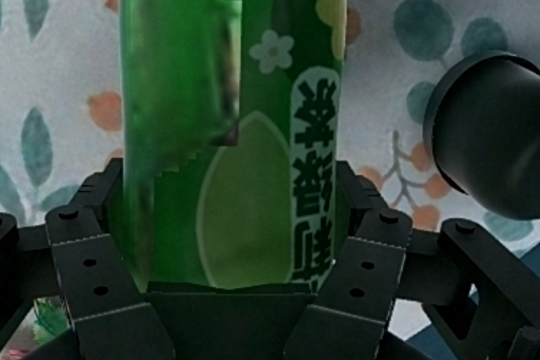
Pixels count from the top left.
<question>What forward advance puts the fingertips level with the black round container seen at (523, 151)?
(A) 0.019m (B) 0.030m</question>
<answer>B</answer>
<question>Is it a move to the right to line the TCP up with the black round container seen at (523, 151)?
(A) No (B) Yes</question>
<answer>B</answer>
